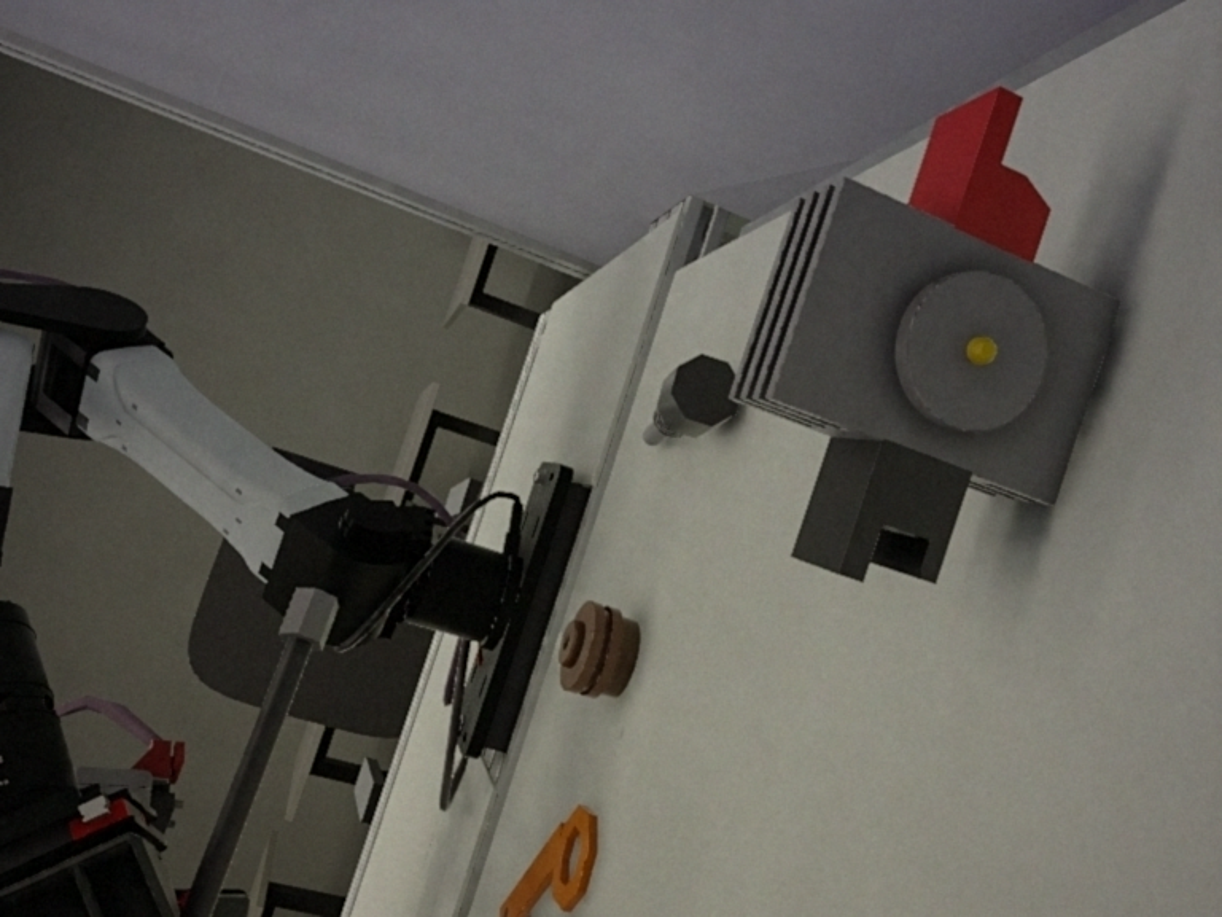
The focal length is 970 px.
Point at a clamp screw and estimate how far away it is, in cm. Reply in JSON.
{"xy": [697, 394], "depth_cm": 43.9}
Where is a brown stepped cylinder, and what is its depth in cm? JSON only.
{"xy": [605, 645], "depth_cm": 46.4}
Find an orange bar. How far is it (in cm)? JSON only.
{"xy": [527, 890], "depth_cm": 49.6}
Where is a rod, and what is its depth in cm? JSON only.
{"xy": [221, 847], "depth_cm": 41.0}
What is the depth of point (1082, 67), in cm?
28.0
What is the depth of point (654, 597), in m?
0.475
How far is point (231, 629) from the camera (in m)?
2.072
